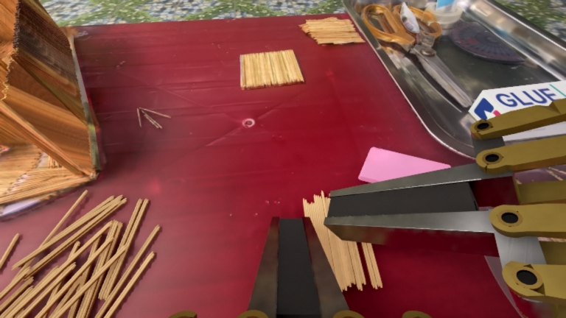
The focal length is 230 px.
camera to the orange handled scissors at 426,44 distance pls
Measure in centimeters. 26.2
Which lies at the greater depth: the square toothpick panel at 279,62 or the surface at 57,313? square toothpick panel at 279,62
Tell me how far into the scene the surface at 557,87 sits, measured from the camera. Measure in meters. 0.195
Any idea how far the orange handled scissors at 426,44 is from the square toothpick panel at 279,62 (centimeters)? 17.1
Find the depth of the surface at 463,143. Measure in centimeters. 15.9
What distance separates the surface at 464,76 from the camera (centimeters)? 24.1
